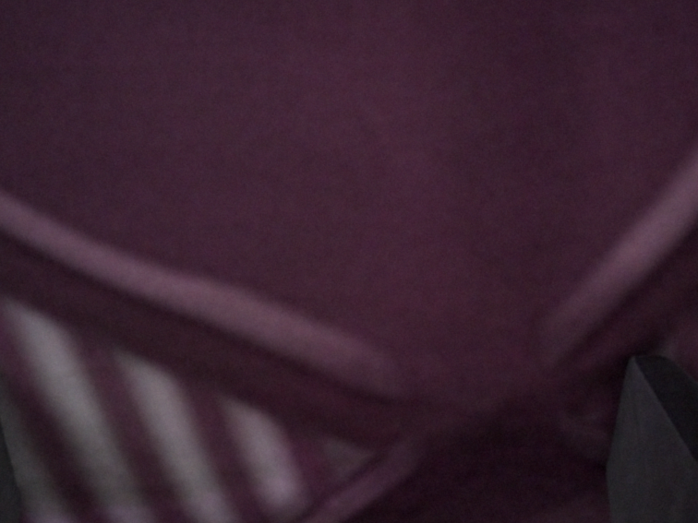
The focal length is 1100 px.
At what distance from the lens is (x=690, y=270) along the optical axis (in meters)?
0.084

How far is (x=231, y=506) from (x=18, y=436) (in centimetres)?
2.0

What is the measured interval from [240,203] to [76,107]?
0.52 inches

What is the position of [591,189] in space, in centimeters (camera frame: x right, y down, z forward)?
(1.8, -0.5, 8.0)

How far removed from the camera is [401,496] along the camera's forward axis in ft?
0.323

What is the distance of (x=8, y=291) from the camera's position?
0.082 metres

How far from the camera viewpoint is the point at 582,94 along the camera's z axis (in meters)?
0.077

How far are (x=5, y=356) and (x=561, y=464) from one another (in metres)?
0.047

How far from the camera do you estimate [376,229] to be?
0.081 m

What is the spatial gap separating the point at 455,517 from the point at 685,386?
3.0 cm

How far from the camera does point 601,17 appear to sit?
0.075 m

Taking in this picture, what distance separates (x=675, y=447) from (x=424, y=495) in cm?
3.0

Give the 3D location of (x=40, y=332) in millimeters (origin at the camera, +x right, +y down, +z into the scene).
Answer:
(-24, 5, 84)

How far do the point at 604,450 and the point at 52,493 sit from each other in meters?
0.047

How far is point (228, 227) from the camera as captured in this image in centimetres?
8.1

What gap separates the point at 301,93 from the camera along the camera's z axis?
7.7 cm

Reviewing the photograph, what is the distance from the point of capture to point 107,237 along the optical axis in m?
0.081

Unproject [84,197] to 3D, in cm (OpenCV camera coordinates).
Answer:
(-1.9, -0.5, 7.9)
